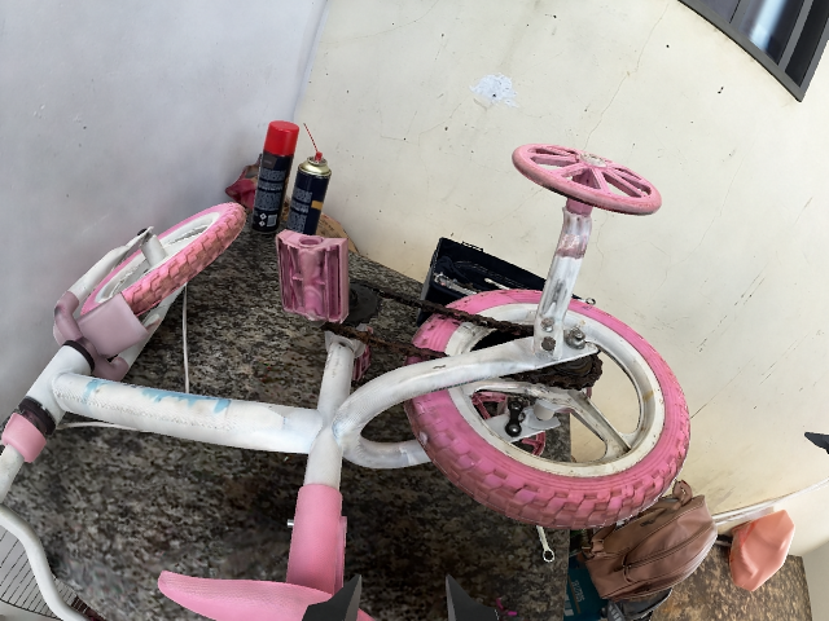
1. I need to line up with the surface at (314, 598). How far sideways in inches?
Close to 1.6 inches to the left.
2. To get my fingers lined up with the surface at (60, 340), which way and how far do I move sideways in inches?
15.9 inches to the left, roughly.
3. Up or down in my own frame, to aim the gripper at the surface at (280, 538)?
Move down.
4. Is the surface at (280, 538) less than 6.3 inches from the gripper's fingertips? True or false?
False
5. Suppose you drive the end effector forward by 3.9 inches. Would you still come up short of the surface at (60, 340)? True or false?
True
